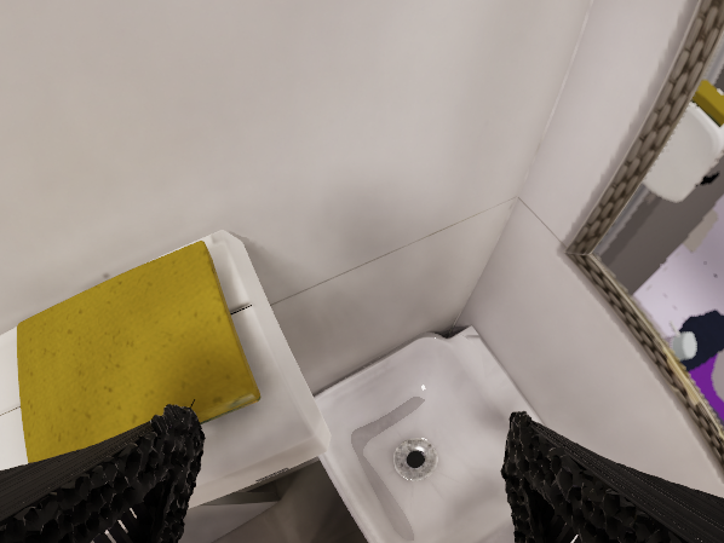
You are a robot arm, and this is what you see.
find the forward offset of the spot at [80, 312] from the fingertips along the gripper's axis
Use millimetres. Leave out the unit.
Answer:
48
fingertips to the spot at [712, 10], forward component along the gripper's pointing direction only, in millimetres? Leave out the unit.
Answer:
80
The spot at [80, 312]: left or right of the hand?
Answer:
left
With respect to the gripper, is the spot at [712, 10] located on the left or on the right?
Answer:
right
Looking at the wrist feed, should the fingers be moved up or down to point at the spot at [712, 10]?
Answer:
up
